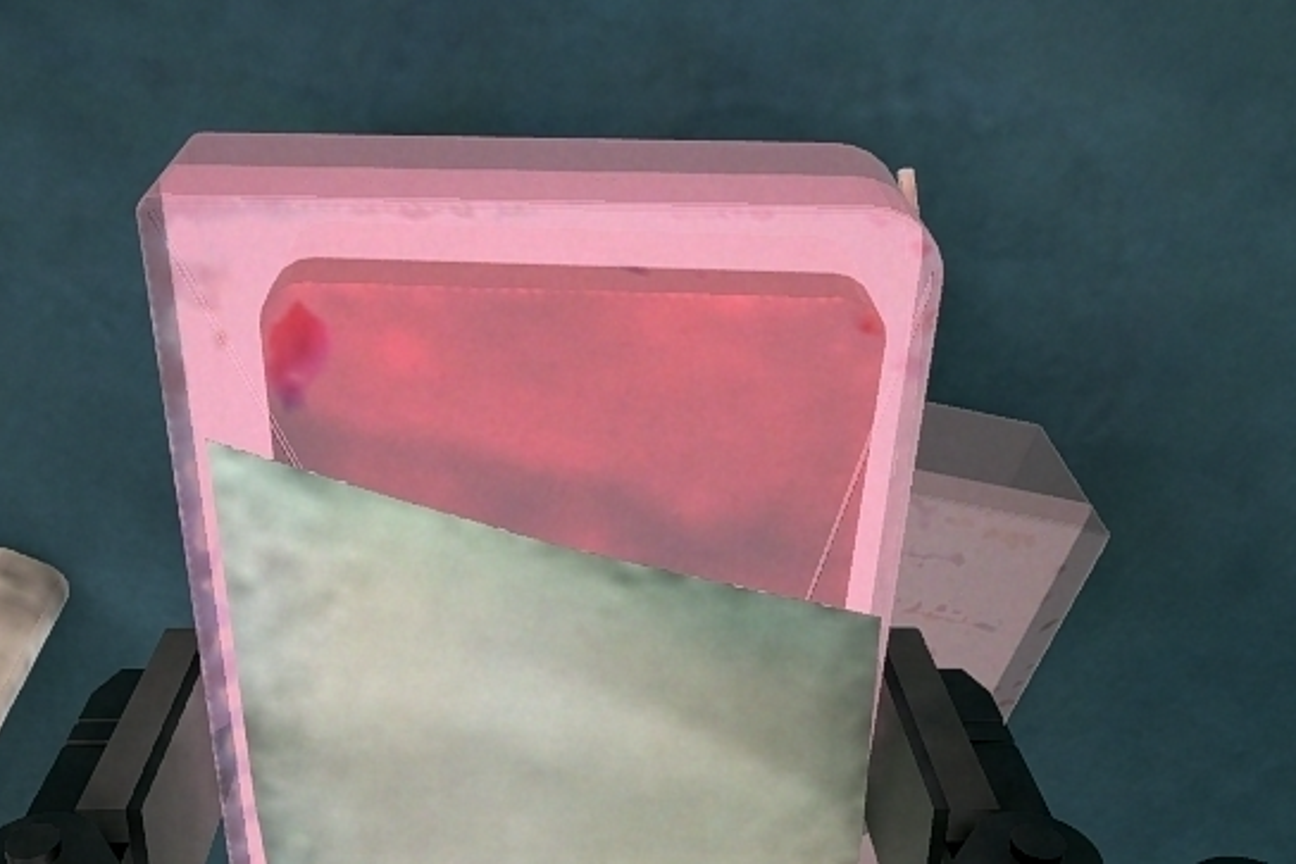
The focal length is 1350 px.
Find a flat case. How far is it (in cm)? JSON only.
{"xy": [575, 477], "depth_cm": 14.3}
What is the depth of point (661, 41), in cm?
19.3
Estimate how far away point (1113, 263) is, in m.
0.212
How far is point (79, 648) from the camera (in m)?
0.246
